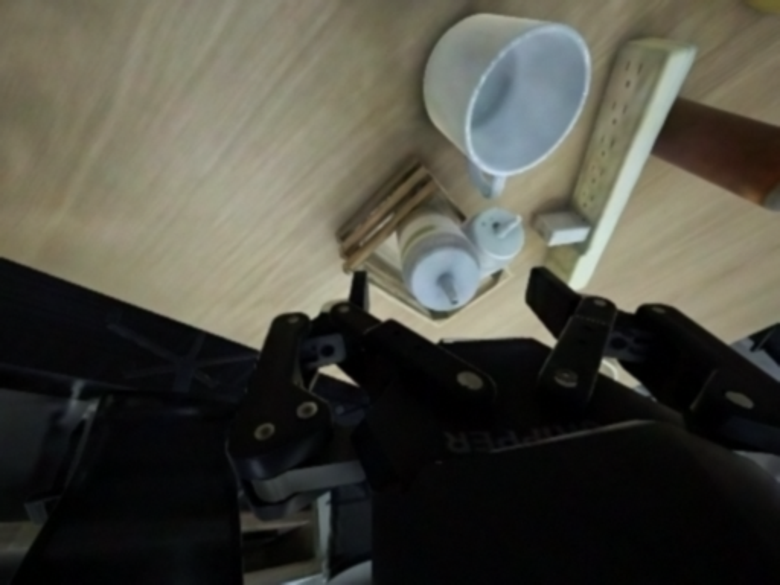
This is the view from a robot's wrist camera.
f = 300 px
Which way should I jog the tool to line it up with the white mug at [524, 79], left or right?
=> Right!
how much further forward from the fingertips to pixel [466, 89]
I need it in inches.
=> Approx. 1.7 in.
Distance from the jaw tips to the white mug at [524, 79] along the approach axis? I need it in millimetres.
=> Around 109 mm forward.
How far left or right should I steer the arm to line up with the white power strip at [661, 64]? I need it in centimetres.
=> Something like 17.2 cm right.
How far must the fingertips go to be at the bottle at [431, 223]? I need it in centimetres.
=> It's 3.9 cm.
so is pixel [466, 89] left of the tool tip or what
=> no
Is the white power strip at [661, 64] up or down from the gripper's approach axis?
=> Move up.
